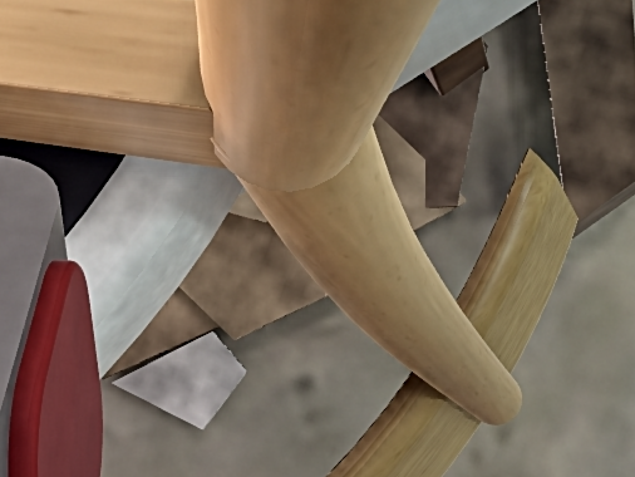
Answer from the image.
**Question:** Checking: how far is the spot at 453,72 from my camera right now, in m? Number only.
**Answer:** 1.093

**Question:** Quick one: depth of the spot at 373,349, in m? Number only.
**Answer:** 1.124

**Question:** If I'm looking through this camera, how far away is the spot at 541,334, in m? Number only.
**Answer:** 1.098

**Question:** For this image, determine the depth of the spot at 382,397. I need it in m. Number only.
**Answer:** 1.115

**Question:** Checking: how far is the spot at 206,397 from my camera right now, in m? Number only.
**Answer:** 1.128

**Question:** From where this photo was taken, how far away is the spot at 55,423, in m? Number only.
**Answer:** 0.118

**Question:** Estimate depth: the spot at 321,370. I need it in m. Number only.
**Answer:** 1.129

